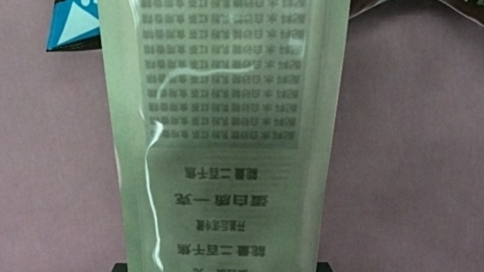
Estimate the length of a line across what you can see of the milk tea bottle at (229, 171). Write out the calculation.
Actual span ≈ 5.0 cm
Opposite edges: (118, 178), (328, 166)
Apparent span = sqrt((328 - 118)^2 + (178 - 166)^2) = 210 px
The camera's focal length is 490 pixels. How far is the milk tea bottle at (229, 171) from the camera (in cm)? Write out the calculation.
Depth = focal length * actual span / apparent span = 490 * 5.0 / 210 = 11.7 cm
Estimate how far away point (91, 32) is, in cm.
18.8
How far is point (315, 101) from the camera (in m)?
0.105
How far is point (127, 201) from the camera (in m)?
0.121
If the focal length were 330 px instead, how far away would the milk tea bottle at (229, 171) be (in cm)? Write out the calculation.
Depth = focal length * actual span / apparent span = 330 * 5.0 / 210 = 7.9 cm
